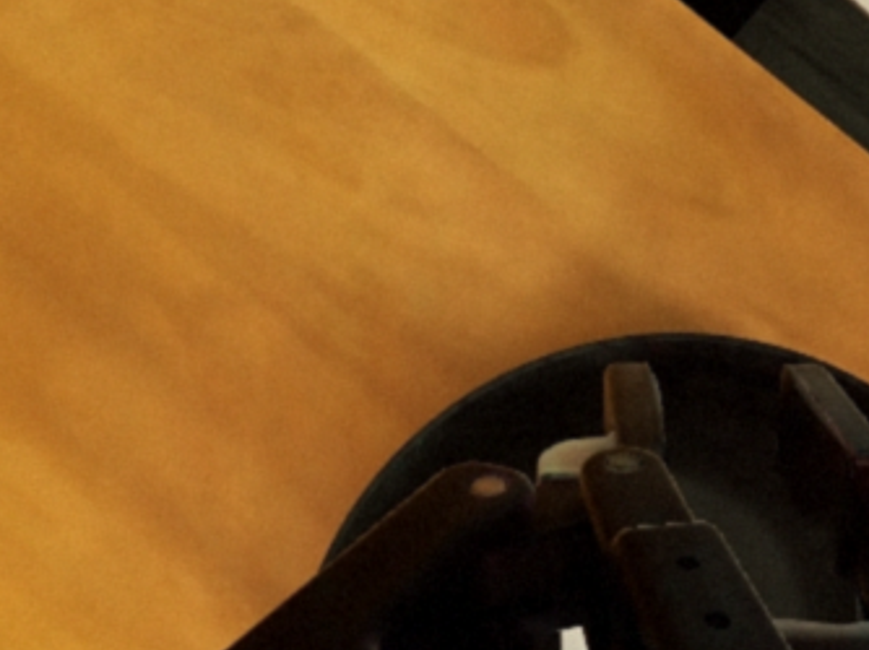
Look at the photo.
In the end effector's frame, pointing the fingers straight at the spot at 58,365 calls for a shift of 172 mm to the left and 27 mm down.
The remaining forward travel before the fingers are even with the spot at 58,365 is 91 mm.
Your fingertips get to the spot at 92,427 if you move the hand 163 mm to the left, 44 mm down and 85 mm forward.
